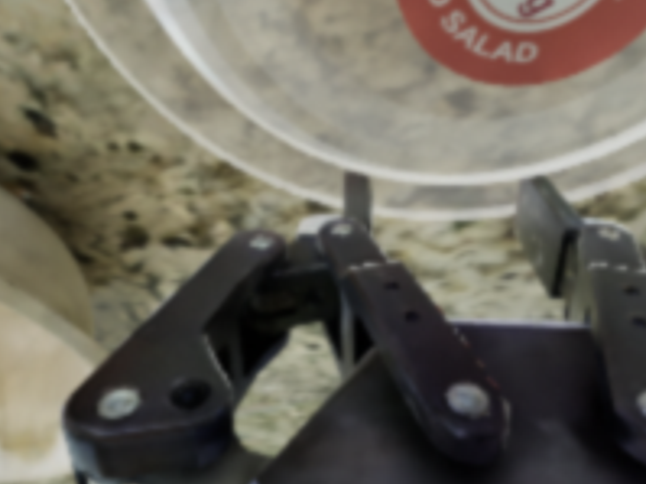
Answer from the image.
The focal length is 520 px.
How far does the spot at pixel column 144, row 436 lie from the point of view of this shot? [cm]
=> Roughly 7.4 cm from the viewpoint.
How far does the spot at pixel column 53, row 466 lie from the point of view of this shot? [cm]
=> Roughly 24.3 cm from the viewpoint.
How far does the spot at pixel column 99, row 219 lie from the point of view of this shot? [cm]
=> Roughly 20.7 cm from the viewpoint.
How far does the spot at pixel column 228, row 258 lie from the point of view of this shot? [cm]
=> Roughly 11.1 cm from the viewpoint.
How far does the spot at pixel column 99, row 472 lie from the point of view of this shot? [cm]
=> Roughly 7.7 cm from the viewpoint.
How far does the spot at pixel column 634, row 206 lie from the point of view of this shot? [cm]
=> Roughly 18.1 cm from the viewpoint.
